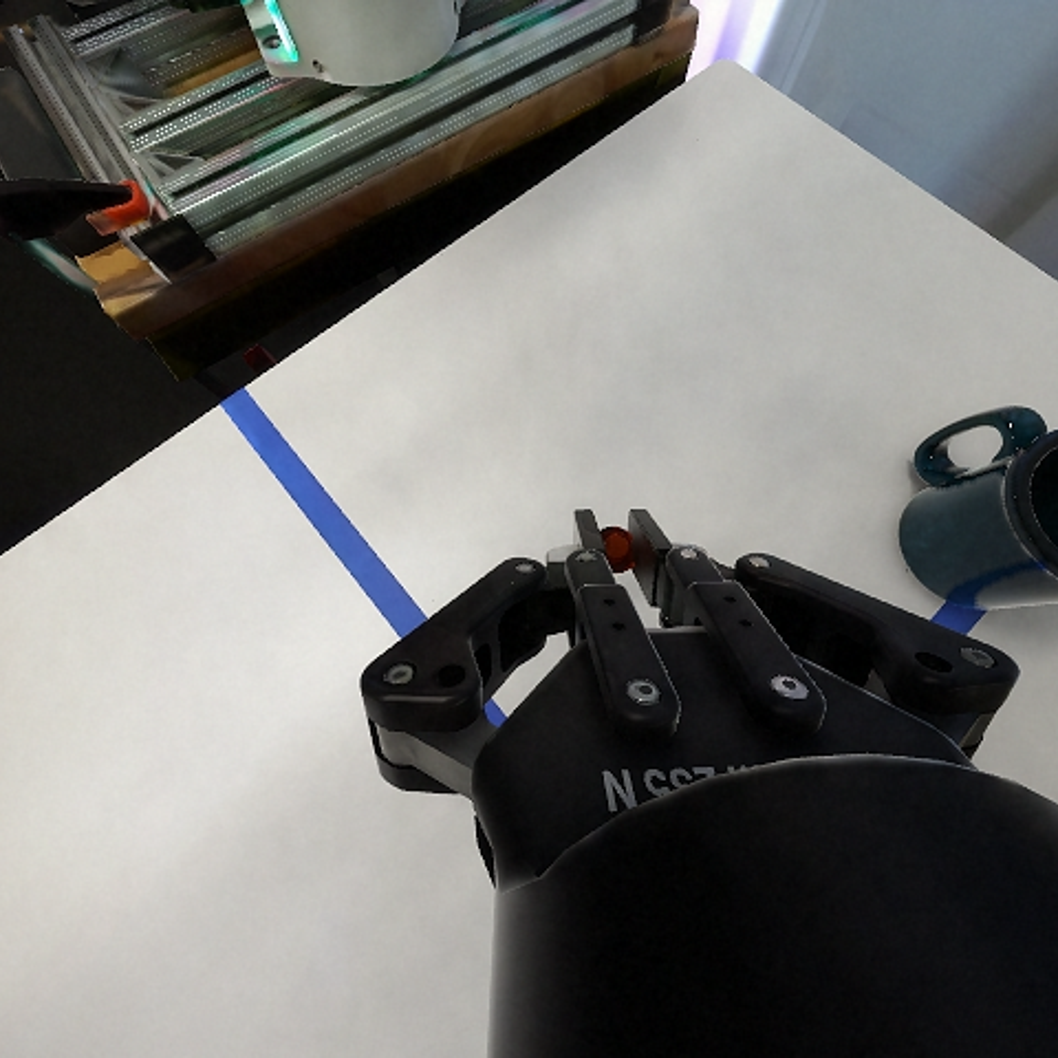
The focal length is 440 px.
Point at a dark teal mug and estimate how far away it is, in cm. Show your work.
Pixel: (992, 532)
Edge pixels: (1049, 432), (1056, 603)
Apparent size = √((1056 − 1049)² + (603 − 432)²) = 171 px
True size ≈ 10.1 cm
Distance = focal length × true size ÷ apparent size = 440 × 10.1 ÷ 171 = 26.0 cm
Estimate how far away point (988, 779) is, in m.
0.04
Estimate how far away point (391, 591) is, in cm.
32.2
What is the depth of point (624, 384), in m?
0.37
